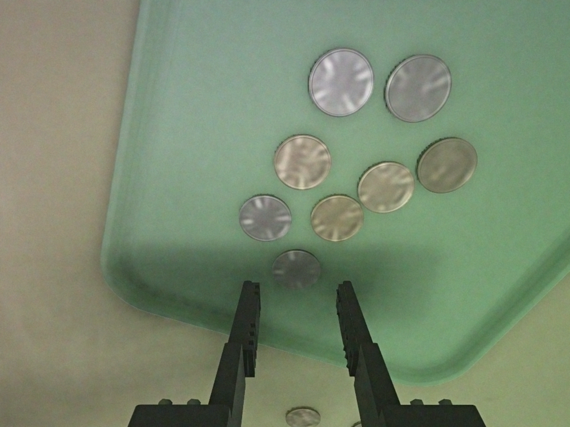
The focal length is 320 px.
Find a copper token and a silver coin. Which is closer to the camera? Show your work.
Copper token: at (297, 164), depth ~ 13.3 cm
Silver coin: at (288, 265), depth ~ 15.7 cm
Compare the depths: 13.3 < 15.7
Closer: copper token
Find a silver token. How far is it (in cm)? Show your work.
Location: (333, 82)
Endpoints: (309, 82), (374, 82)
Size in the image = 374 - 309 = 65 px
Actual size ~ 2.4 cm
Depth = focal length * actual size / size in the image = 320 * 2.4 / 65 = 11.8 cm
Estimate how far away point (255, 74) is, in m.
0.120
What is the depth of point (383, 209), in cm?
14.2
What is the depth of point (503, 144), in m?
0.130
